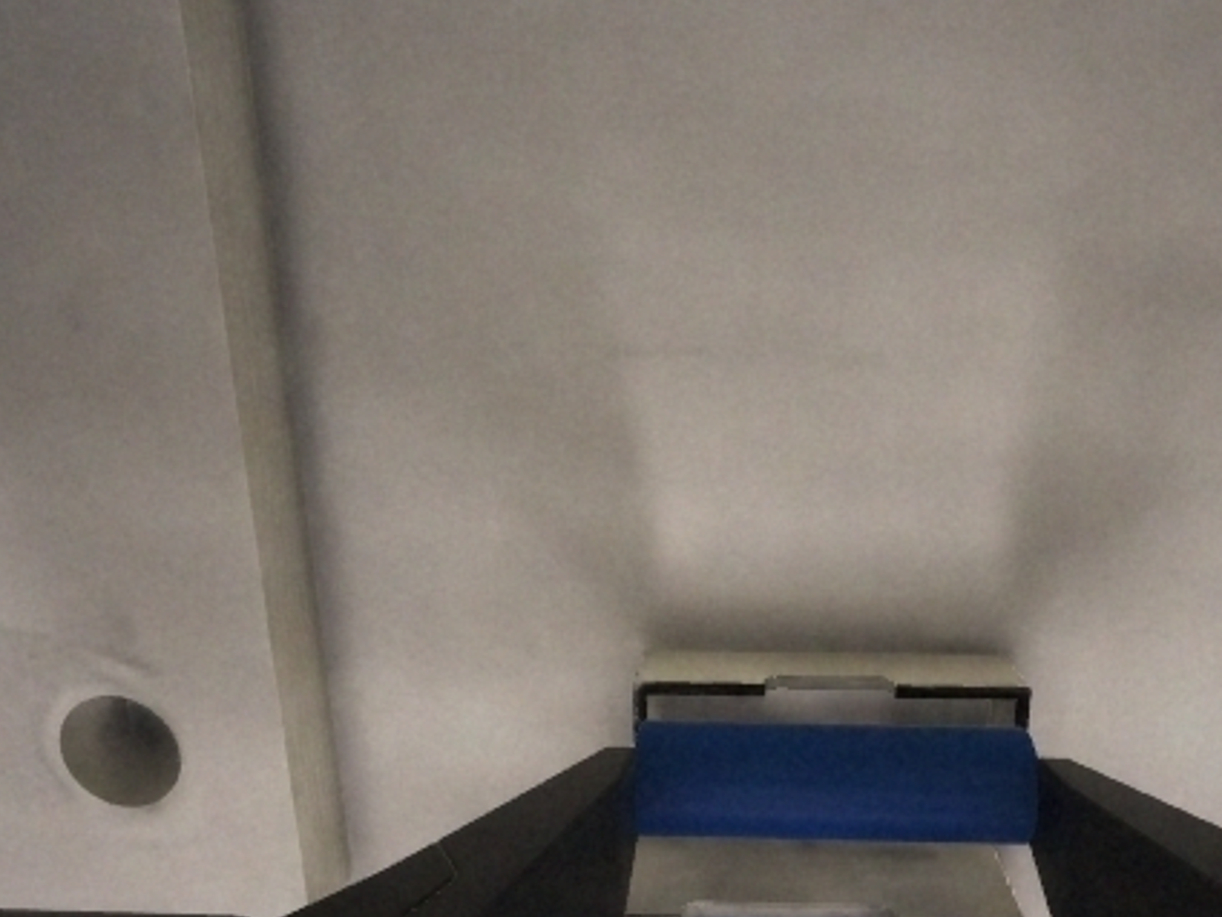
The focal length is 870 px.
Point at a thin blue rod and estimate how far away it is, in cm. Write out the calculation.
Position in the image: (780, 797)
Edge pixels: (636, 778), (1037, 785)
Span in the image = √((1037 − 636)² + (785 − 778)²) = 401 px
Actual span ≈ 4.8 cm
Depth = focal length × actual span ÷ span in the image = 870 × 4.8 ÷ 401 = 10.4 cm
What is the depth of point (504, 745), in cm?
13.7
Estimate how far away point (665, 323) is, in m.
0.12
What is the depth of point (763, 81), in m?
0.11
